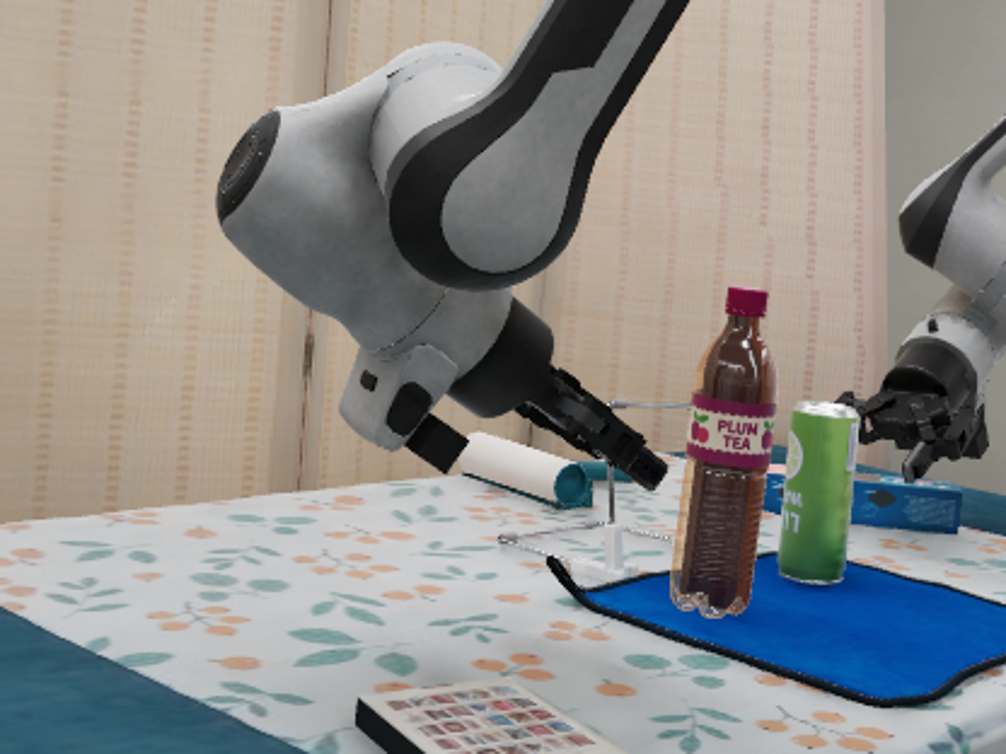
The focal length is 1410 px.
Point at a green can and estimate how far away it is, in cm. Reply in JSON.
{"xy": [830, 462], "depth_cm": 114.8}
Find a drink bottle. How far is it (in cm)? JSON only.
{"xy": [719, 467], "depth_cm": 102.0}
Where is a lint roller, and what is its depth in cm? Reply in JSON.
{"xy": [557, 472], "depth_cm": 135.6}
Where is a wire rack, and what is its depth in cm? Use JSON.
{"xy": [610, 566], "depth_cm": 111.5}
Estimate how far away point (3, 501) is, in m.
1.377
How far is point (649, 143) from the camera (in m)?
1.927
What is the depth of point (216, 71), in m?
1.432
